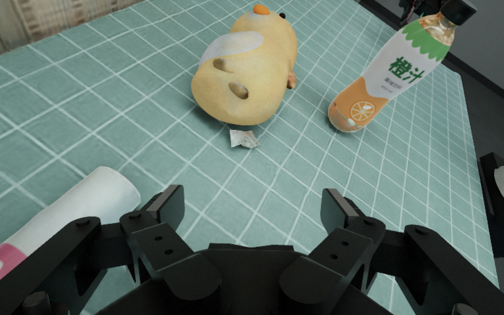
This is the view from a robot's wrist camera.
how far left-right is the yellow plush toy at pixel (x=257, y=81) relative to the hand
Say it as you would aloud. four millimetres right
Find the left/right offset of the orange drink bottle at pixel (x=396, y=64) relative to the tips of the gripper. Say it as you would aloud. one hundred seventy-one millimetres right
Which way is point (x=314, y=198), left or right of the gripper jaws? right
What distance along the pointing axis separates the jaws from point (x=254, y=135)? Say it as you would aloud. one hundred seventy-two millimetres
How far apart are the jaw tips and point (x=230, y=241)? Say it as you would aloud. one hundred eleven millimetres
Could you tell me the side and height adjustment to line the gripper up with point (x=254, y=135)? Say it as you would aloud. zero millimetres right; eleven millimetres up
